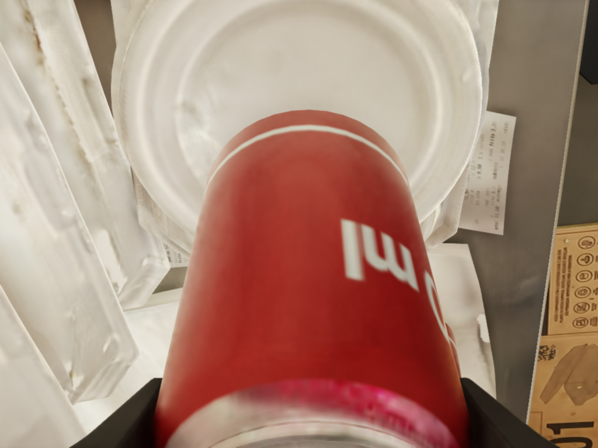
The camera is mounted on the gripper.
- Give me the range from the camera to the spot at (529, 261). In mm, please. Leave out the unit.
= 416
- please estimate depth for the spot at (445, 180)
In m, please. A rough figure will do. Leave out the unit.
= 0.26
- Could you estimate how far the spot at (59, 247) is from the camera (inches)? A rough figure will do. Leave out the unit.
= 11
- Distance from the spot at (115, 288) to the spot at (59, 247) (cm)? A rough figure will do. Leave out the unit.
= 7
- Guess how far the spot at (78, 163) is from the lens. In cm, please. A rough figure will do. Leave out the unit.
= 32
